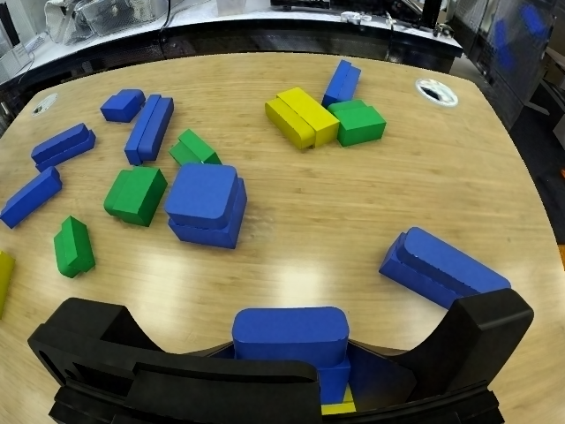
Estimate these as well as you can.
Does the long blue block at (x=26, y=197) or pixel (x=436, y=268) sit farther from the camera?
The long blue block at (x=26, y=197)
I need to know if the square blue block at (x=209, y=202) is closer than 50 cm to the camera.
Yes
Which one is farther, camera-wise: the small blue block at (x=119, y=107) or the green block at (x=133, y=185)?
The small blue block
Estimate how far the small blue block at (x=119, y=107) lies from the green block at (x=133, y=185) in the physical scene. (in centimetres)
About 19.4 cm
